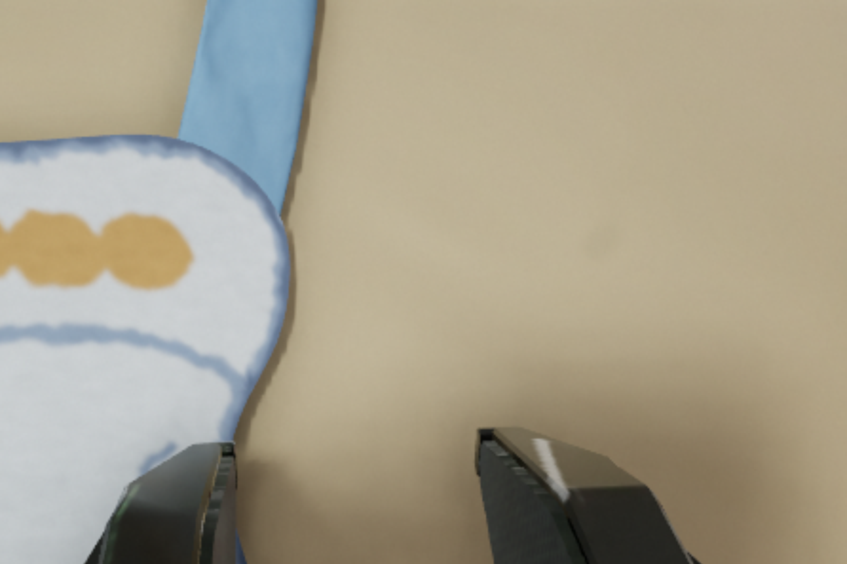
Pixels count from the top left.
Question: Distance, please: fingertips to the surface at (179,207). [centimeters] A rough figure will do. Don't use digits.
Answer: Four centimetres

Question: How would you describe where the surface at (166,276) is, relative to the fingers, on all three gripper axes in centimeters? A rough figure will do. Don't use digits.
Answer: Left two centimetres, up one centimetre, forward two centimetres

